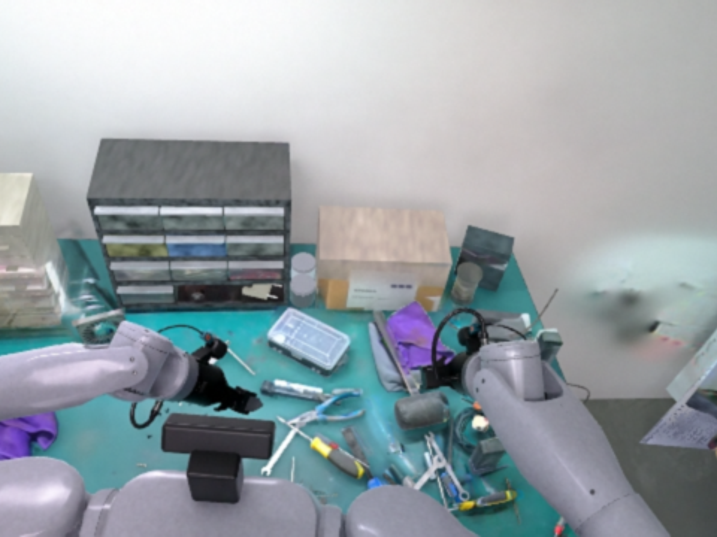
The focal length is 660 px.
the dark grey box at (499, 246) distance from the cardboard box at (372, 264) (m) = 0.3
the clear lidded parts box at (303, 339) width, estimated (m) = 0.1
camera proximity the dark grey box at (499, 246) vs the dark grey mallet at (435, 406) = dark grey mallet
